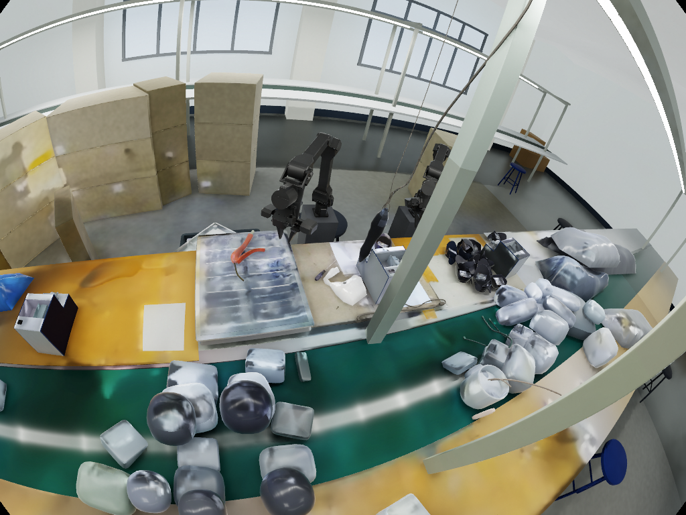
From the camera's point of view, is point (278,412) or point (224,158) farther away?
point (224,158)
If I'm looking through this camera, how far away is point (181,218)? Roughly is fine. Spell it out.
eighty-six inches
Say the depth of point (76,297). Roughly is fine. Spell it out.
twenty-eight inches
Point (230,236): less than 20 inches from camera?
nope
